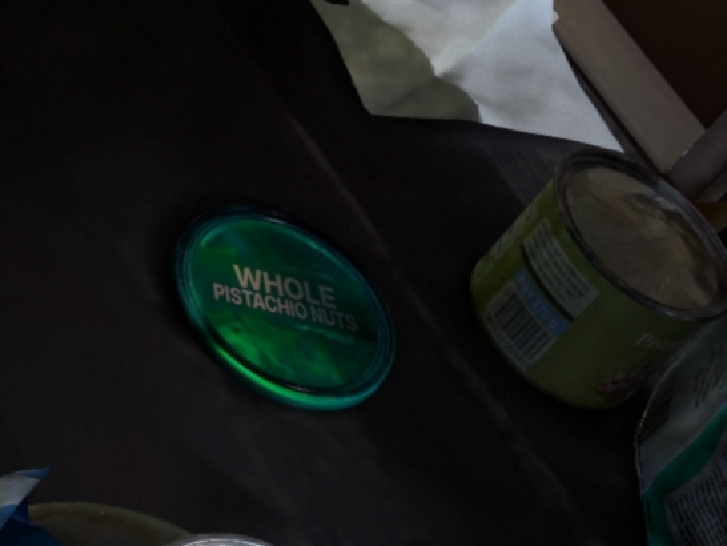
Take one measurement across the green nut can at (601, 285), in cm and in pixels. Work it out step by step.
Actual size ≈ 8.0 cm
Endpoints: (525, 209), (672, 356)
Size in the image = sqrt((672 - 525)^2 + (356 - 209)^2) = 208 px
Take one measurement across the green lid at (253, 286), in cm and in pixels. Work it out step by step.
Actual size ≈ 8.9 cm
Endpoints: (182, 233), (382, 382)
Size in the image = sqrt((382 - 182)^2 + (382 - 233)^2) = 249 px
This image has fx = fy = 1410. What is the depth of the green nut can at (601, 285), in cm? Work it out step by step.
Depth = focal length * actual size / size in the image = 1410 * 8.0 / 208 = 54.2 cm
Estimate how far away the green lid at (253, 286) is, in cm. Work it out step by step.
Depth = focal length * actual size / size in the image = 1410 * 8.9 / 249 = 50.4 cm
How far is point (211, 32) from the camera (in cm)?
60.5
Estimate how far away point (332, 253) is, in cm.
53.9
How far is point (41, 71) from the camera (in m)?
0.533
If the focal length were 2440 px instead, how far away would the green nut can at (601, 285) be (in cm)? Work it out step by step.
Depth = focal length * actual size / size in the image = 2440 * 8.0 / 208 = 93.8 cm
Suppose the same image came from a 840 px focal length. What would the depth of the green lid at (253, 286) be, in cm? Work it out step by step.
Depth = focal length * actual size / size in the image = 840 * 8.9 / 249 = 30.0 cm
